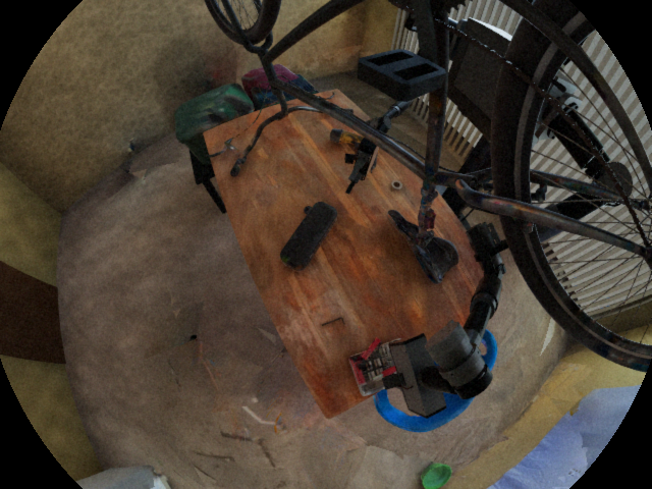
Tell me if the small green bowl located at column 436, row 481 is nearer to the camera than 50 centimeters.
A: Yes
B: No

B

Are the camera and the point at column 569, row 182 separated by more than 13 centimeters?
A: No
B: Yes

B

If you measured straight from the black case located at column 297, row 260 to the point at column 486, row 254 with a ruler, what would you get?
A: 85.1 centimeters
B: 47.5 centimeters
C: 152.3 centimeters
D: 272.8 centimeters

B

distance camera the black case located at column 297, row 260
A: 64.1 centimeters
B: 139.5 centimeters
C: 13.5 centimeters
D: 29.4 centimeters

A

